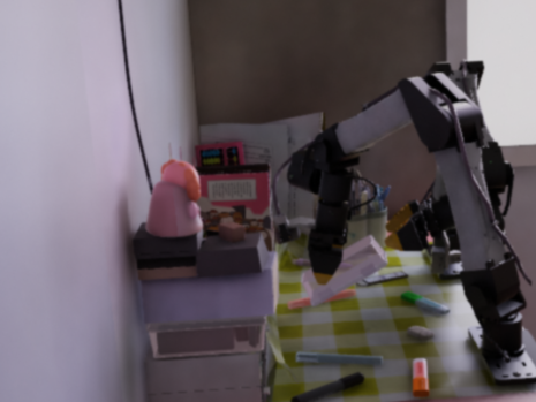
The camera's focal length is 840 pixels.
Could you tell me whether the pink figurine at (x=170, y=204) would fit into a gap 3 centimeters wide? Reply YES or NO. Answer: NO
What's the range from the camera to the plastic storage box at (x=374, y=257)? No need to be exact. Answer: Approximately 152 centimeters.
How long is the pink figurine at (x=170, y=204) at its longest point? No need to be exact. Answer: Estimated 10 centimeters.
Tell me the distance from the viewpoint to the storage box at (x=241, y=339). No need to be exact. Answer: 117 centimeters or so.
